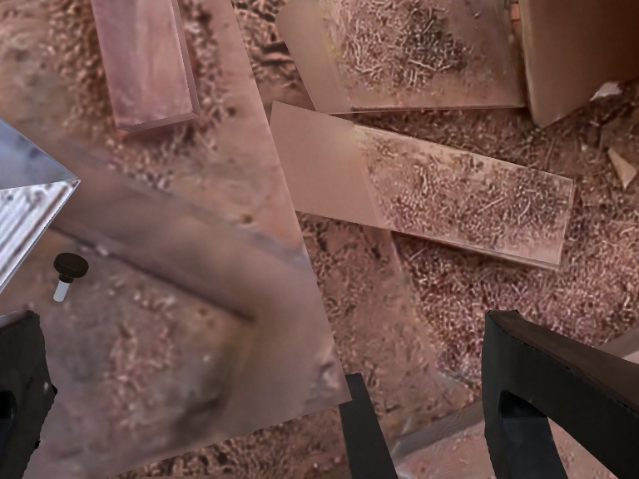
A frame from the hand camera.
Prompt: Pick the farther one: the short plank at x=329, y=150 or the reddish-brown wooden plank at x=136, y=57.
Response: The short plank.

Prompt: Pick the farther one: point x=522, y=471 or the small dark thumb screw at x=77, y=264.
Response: The small dark thumb screw at x=77, y=264.

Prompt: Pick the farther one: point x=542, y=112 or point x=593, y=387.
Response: Point x=542, y=112.

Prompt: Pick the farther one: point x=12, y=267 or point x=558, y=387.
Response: Point x=12, y=267.

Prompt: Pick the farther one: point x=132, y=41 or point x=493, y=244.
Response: Point x=493, y=244.

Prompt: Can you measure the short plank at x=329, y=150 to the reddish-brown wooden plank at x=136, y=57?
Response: Approximately 29.4 in.

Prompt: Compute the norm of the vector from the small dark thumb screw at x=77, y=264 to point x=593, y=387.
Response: Approximately 11.6 in.

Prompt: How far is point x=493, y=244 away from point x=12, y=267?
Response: Approximately 33.8 in.

